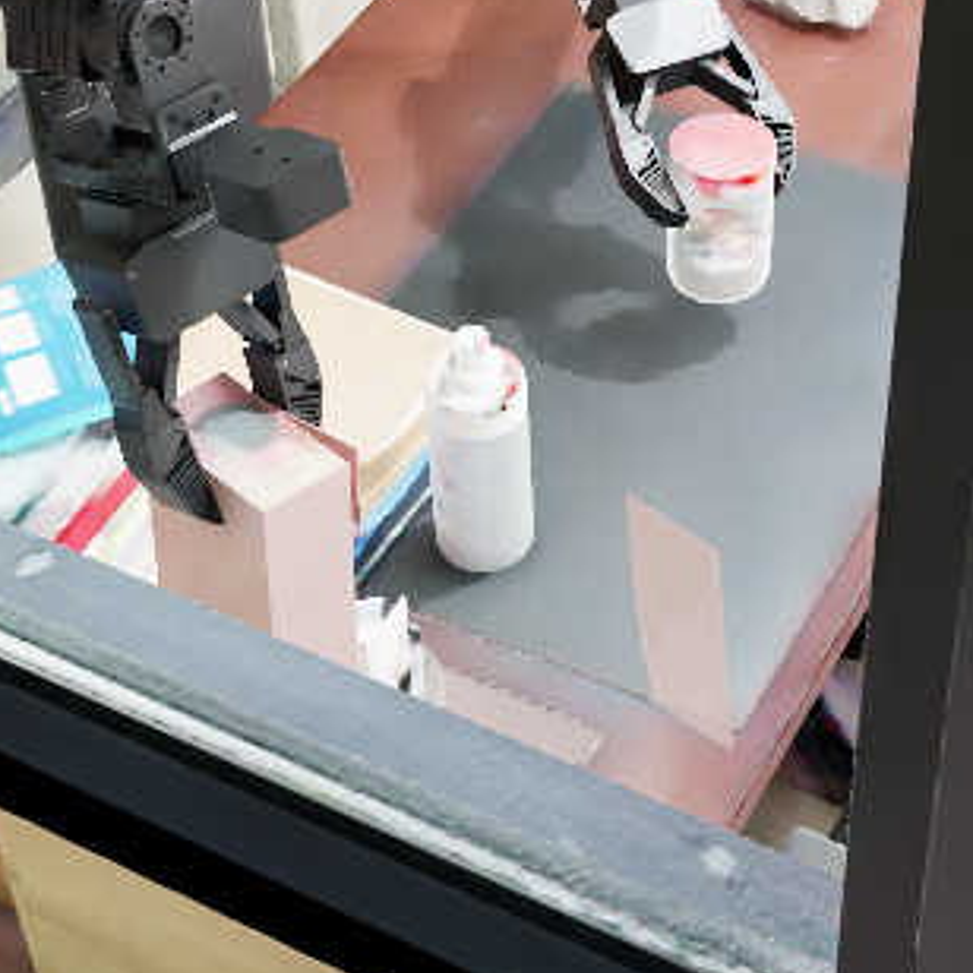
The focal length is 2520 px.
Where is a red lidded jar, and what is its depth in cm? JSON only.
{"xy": [718, 235], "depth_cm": 163.9}
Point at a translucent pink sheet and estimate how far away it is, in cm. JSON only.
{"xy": [671, 652], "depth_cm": 143.7}
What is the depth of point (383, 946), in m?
0.925
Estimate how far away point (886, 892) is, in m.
0.744
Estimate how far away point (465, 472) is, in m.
1.508
